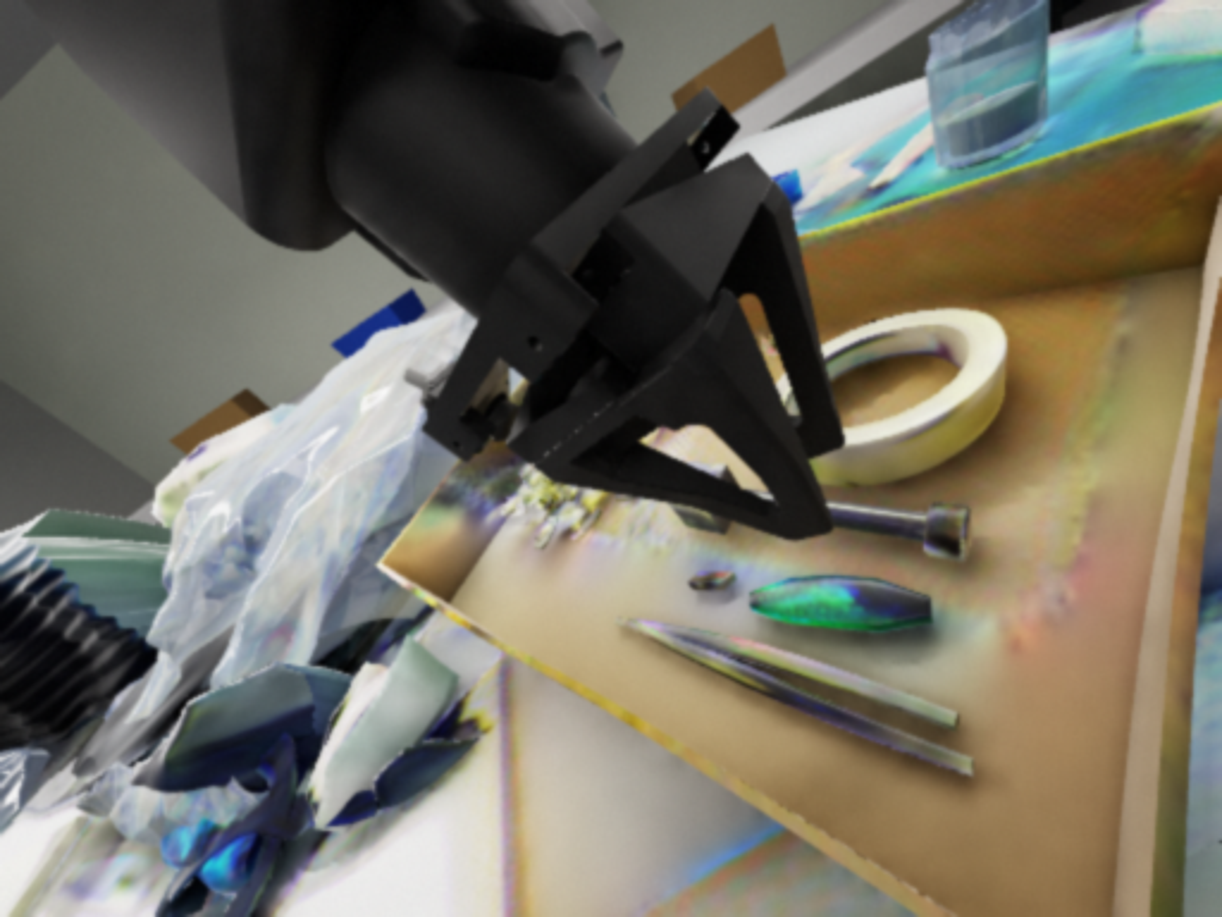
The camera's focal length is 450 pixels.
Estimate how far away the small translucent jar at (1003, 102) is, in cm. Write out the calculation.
Physical span ≈ 9.7 cm
Endpoints: (973, 45), (1023, 140)
Span in pixels = √((1023 − 973)² + (140 − 45)²) = 107 px
Distance = focal length × physical span / span in pixels = 450 × 9.7 / 107 = 40.8 cm
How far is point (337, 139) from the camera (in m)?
0.084
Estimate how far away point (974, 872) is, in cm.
11.7
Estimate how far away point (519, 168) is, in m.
0.083
